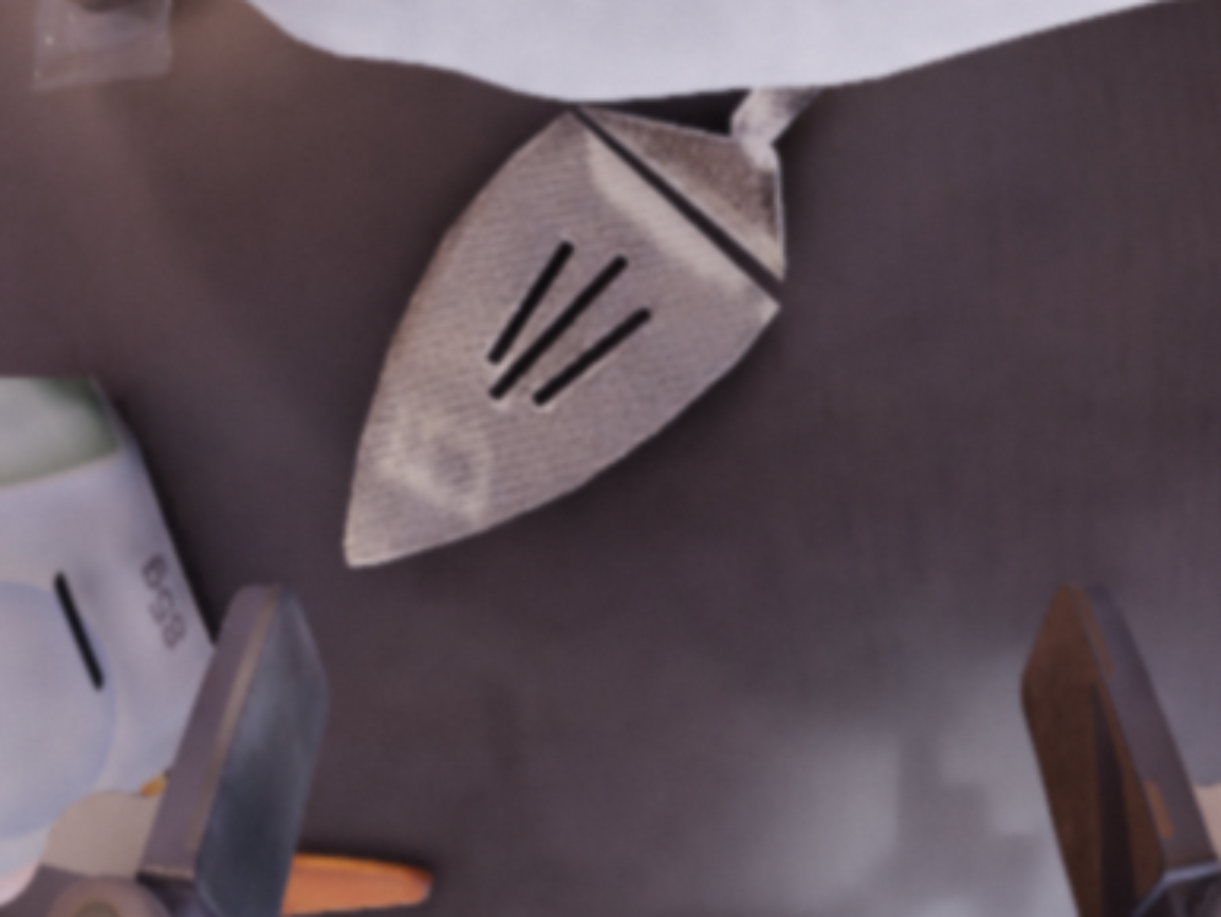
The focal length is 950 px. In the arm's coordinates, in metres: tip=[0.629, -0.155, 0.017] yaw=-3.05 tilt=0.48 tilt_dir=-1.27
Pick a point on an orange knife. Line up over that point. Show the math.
Orange knife: at (318, 893)
Where the gripper would land: (712, 430)
Error right in the image ≈ -0.105 m
Error up in the image ≈ -0.134 m
Image right, in the arm's axes = (cos(yaw), sin(yaw)) = (cos(-3.05), sin(-3.05)) = (-0.996, -0.091)
Image up, in the arm's axes = (-sin(yaw), cos(yaw)) = (0.091, -0.996)
Move = error right × image right + error up × image up = -0.105 × (-0.996, -0.091) + (-0.134) × (0.091, -0.996) = (0.092, 0.143) m
Goal = tip + move = (0.629, -0.155) + (0.092, 0.143) = (0.721, -0.012) m
Length of the move = √(0.092² + 0.143²) = 0.170 m
Already lined up (within 0.02 m)? 0.170 ≥ 0.02, so no
